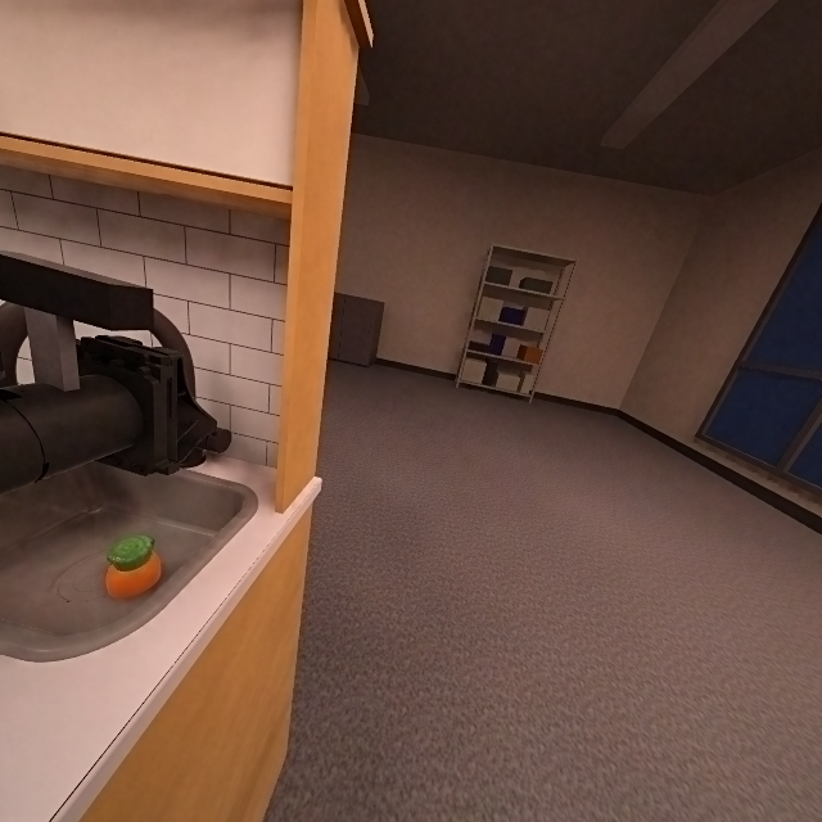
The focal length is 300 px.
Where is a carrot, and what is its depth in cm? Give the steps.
Position in the image: (131, 572)
Edges: (133, 535), (133, 595)
Size in the image = 595 - 535 = 60 px
Actual size ~ 5.1 cm
Depth = focal length * actual size / size in the image = 300 * 5.1 / 60 = 25.5 cm
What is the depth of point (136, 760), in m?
0.17
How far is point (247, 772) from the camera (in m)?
0.38
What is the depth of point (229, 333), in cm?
33.7
